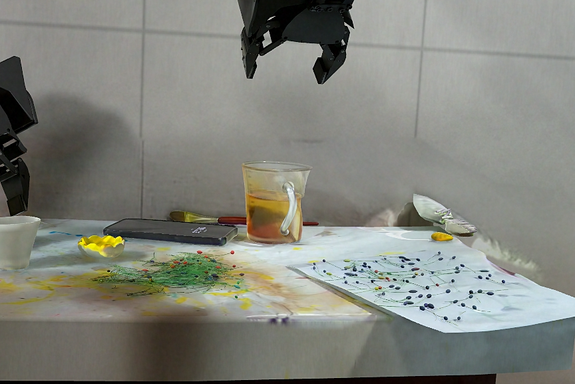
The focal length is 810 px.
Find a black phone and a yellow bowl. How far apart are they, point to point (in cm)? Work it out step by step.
Black phone: at (178, 233), depth: about 105.6 cm
Yellow bowl: at (98, 248), depth: about 91.9 cm
Difference in the image plane: about 6.8 cm
Depth difference = 105.6 - 91.9 = 13.7 cm
Total distance = sqrt(difference in the image plane^2 + depth difference^2) = sqrt(6.8^2 + 13.7^2) = 15.3 cm
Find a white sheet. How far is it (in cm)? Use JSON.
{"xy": [404, 285], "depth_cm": 86.9}
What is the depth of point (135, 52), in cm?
113.1
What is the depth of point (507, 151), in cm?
122.7
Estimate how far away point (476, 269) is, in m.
0.947
